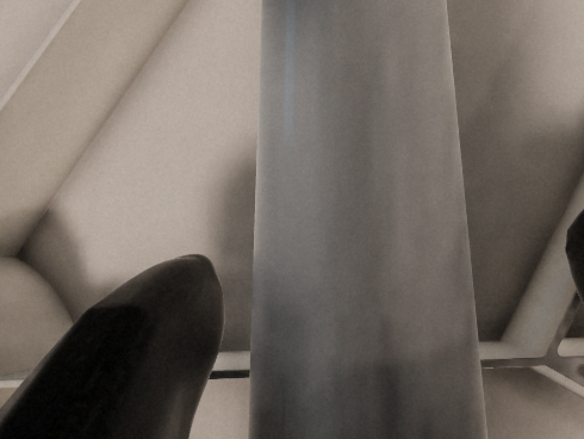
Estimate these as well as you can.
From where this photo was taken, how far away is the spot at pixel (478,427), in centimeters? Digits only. 7.8
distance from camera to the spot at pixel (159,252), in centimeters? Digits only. 15.3
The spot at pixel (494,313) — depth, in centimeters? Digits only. 13.9
